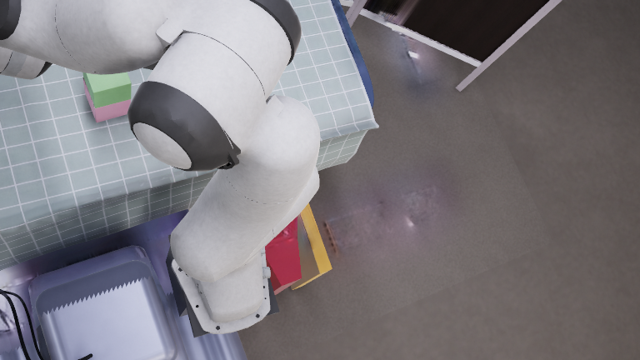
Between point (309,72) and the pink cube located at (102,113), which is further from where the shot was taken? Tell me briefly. Looks like point (309,72).
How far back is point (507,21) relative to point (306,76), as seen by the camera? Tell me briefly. 0.61 metres behind.
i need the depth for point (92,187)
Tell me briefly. I'd estimate 1.22 metres.
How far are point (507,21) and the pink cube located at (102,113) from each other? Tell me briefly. Roughly 1.38 metres.
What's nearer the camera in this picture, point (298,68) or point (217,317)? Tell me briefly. Pretty sure it's point (217,317).
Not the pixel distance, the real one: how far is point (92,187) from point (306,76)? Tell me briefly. Best guess: 0.53 metres.
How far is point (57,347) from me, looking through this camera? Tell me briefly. Close to 1.09 metres.
